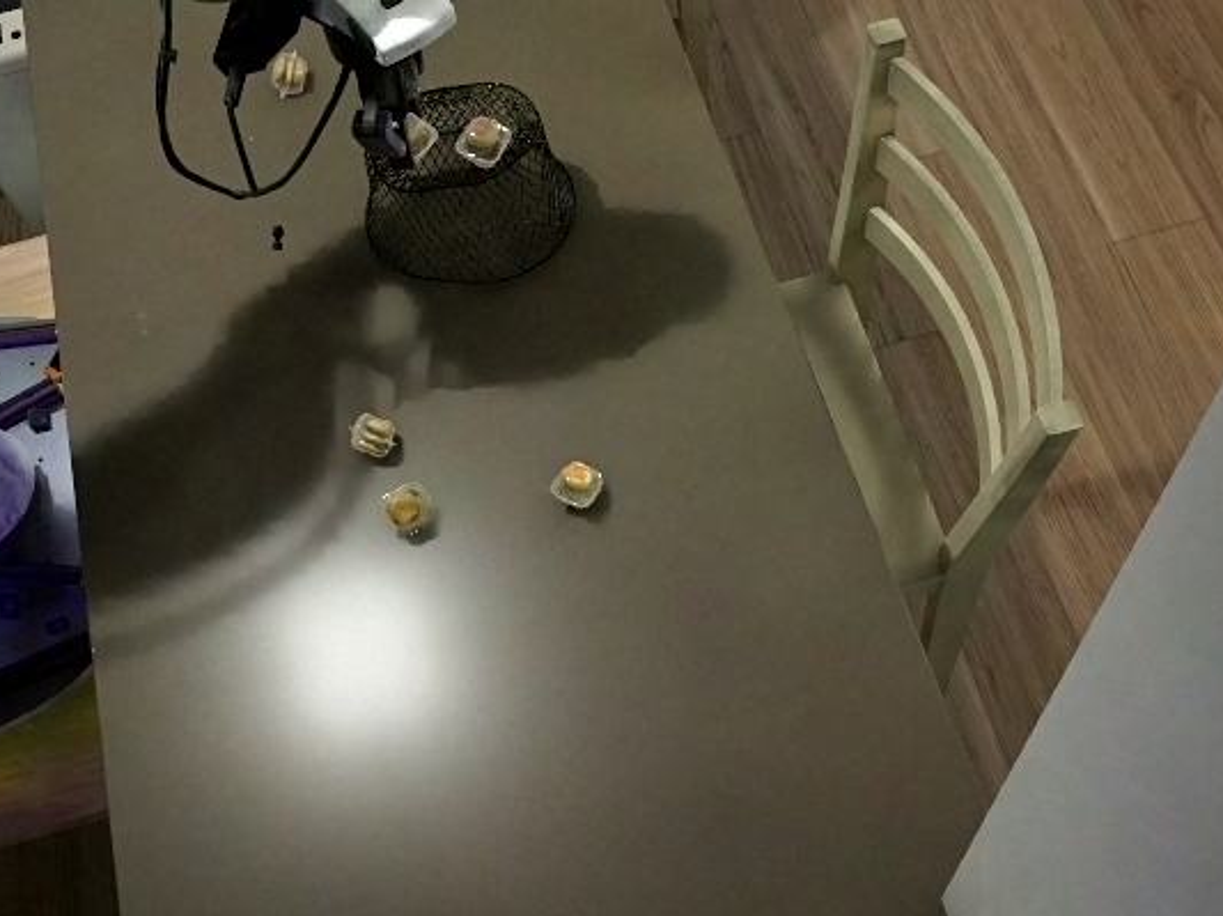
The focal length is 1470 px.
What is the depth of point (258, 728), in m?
1.165
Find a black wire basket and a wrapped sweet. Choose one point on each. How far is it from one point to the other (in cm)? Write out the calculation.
Black wire basket: pixel (455, 182), depth ≈ 125.0 cm
Wrapped sweet: pixel (407, 501), depth ≈ 120.0 cm
Offset in the image plane ≈ 27.2 cm
Depth offset = 125.0 - 120.0 = 5.0 cm
Distance = sqrt(offset in the image plane^2 + depth offset^2) = sqrt(27.2^2 + 5.0^2) = 27.7 cm
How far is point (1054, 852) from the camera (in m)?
0.698
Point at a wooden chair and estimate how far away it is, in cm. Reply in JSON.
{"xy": [928, 554], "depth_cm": 147.0}
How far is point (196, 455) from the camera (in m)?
1.287
